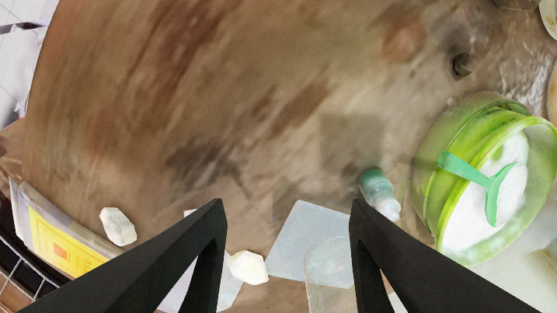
- Give the distance from the end effector fingertips to the flat sheet at (303, 217). Tell me briefly.
- Close to 4.8 in.
- Determine the axial distance between the fingertips and the surface at (552, 130). Tell me briefly.
- Something like 2.0 in.
- From the wrist camera view, how far is the green spoon from the fingertips? Tell me briefly.
- Looks like 8.9 in.
- How far apart sideways are the gripper tips and the small green dropper bottle at (373, 182), and in what direction? Tell me briefly.
- Should be 2.4 in to the right.
- How far left or right of the fingertips is the surface at (552, 130)? Answer in a sentence.
- My estimate is 8.2 in to the right.
- How far are the gripper fingertips from the surface at (103, 257)? Tell me briefly.
- 9.8 in, roughly.
- Estimate the straight-line distance from the gripper tips to the surface at (127, 218). Tell me briefly.
- Estimated at 7.7 in.
- what is distance of the small green dropper bottle at (373, 182) to the camera
Tell me briefly.
- Close to 7.1 in.
